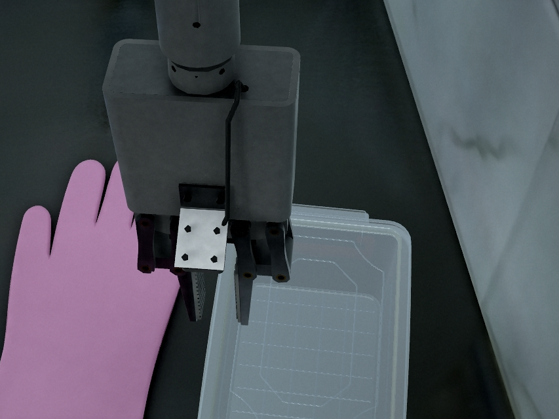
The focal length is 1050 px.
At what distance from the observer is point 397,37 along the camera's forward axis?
100.4cm

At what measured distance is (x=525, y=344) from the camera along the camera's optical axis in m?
0.754

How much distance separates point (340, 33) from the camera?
1024 mm

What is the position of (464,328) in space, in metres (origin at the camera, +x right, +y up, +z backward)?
(0.149, -0.097, -0.848)

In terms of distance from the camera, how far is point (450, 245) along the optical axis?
891 mm

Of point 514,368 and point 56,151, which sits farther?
point 56,151

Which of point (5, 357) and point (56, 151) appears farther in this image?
point (56, 151)

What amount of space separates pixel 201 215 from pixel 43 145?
0.405 m

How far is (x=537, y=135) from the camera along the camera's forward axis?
0.679 meters

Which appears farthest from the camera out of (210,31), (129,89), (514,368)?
(514,368)

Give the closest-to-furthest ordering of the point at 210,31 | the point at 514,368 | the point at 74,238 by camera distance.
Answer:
the point at 210,31, the point at 514,368, the point at 74,238

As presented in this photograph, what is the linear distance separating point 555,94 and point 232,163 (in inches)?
8.57

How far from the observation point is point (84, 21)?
1023mm

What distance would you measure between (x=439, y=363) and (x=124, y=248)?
27.2cm

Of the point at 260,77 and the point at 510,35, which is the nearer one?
the point at 260,77

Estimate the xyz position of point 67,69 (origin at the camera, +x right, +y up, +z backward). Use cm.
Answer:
(-20.1, 13.3, -98.9)

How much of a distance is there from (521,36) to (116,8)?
481 mm

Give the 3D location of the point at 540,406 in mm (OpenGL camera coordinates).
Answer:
(183, -139, -739)

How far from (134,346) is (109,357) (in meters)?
0.021

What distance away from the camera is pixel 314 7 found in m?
1.042

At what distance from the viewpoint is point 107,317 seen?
82.8 centimetres

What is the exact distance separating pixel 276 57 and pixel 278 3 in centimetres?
52.2

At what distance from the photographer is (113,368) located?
2.645 feet
